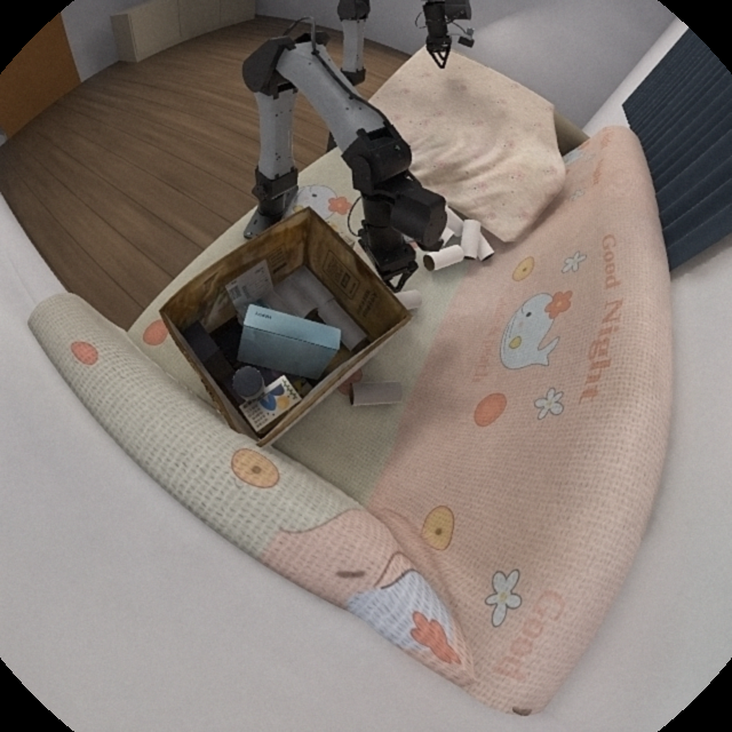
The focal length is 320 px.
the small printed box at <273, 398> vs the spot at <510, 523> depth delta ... 151 millimeters
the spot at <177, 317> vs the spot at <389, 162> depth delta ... 69 millimeters
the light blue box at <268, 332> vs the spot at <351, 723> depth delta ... 366 millimeters
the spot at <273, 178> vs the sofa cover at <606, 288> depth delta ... 155 millimeters
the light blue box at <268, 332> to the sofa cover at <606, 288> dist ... 525 millimeters
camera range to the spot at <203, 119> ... 1278 millimeters
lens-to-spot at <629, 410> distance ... 264 millimeters
